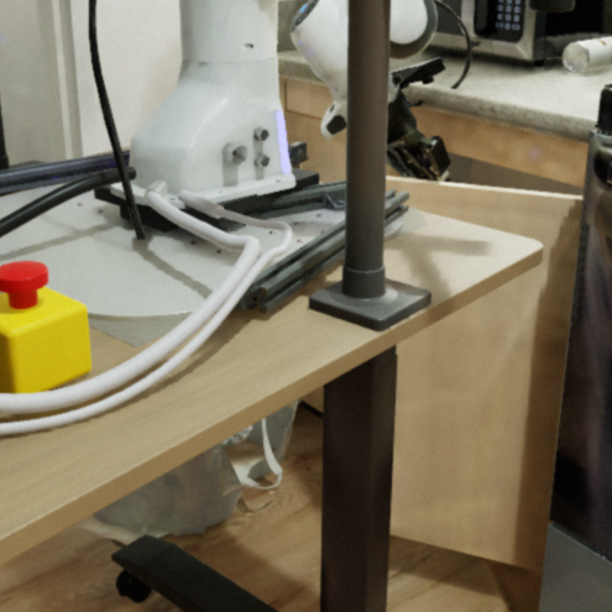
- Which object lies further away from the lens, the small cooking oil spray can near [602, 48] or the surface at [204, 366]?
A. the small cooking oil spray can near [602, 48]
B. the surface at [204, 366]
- A
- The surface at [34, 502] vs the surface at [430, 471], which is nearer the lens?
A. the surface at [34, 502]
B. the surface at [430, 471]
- A
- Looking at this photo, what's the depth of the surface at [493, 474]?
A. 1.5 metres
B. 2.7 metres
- A
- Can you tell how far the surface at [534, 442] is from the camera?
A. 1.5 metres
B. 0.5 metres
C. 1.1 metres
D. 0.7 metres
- A
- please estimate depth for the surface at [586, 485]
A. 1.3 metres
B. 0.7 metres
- A
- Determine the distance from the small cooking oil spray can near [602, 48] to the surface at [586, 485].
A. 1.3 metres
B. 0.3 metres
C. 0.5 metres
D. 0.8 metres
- D
